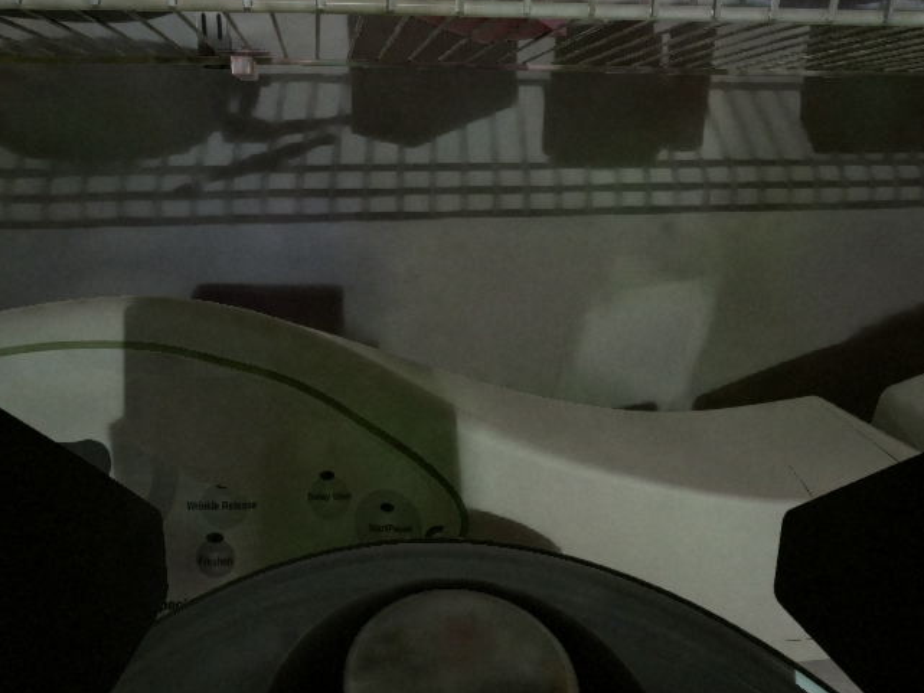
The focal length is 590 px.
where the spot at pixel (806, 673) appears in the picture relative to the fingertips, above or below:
below
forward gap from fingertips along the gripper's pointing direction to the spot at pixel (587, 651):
5mm
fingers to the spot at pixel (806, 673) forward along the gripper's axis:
50mm
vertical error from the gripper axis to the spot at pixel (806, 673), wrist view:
down 63mm
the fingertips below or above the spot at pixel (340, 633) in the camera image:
above
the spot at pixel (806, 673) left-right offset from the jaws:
right 82mm
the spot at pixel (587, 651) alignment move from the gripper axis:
right 17mm, down 19mm
